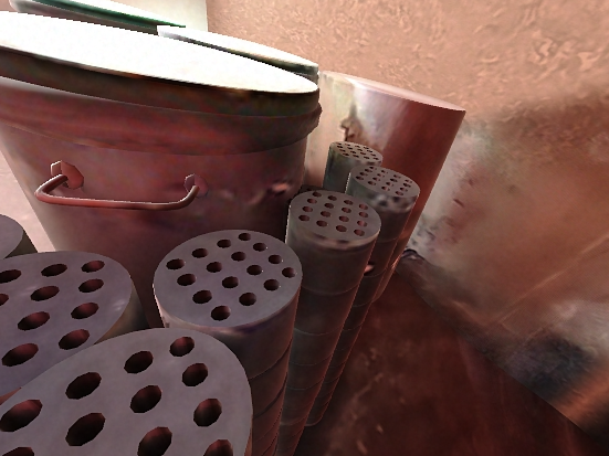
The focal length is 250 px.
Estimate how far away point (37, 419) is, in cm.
10.1
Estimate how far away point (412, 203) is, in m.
0.337
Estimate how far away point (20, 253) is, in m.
0.177
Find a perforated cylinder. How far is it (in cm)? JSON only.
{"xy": [337, 241], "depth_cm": 23.3}
